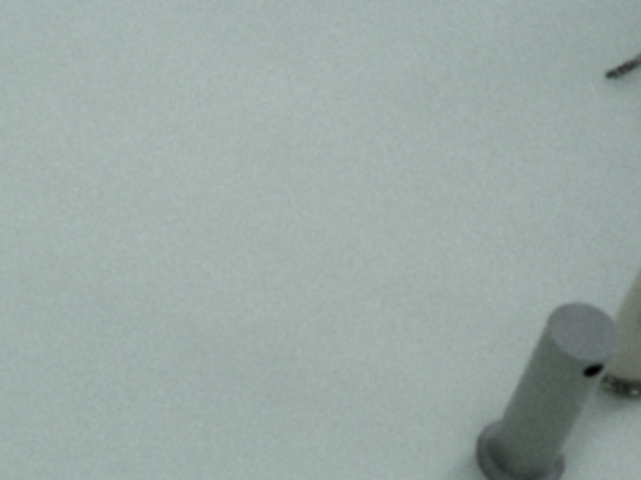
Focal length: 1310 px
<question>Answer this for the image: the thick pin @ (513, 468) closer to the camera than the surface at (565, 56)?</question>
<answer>Yes.</answer>
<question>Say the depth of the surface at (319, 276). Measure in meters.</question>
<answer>0.443 m.</answer>
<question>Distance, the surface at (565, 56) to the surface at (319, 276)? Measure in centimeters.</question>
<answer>15.8 cm.</answer>
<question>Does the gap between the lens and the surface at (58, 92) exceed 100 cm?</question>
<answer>No.</answer>
